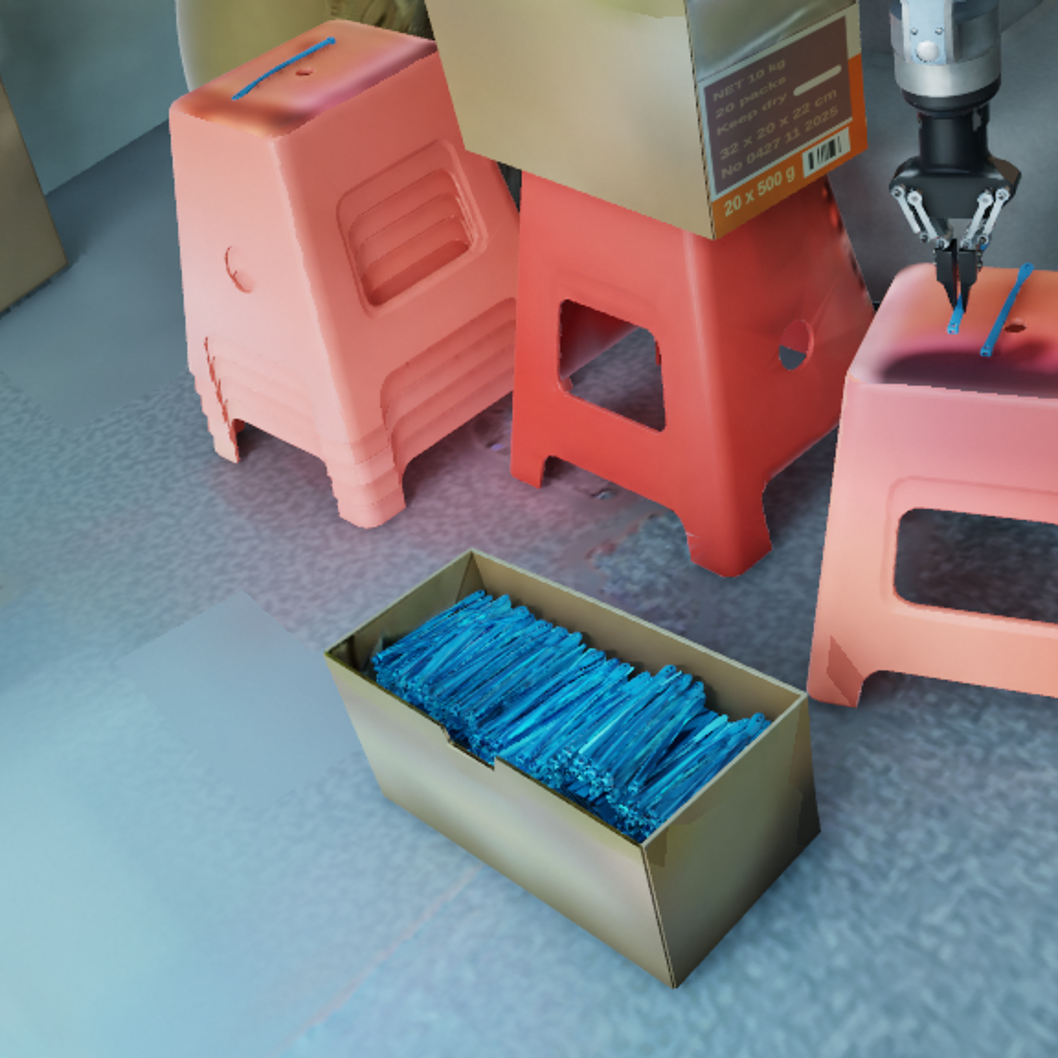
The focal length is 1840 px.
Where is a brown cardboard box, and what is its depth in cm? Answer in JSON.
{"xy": [676, 866], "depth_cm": 132.0}
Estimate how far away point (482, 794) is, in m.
1.43
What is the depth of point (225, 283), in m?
1.89
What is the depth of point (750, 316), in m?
1.68
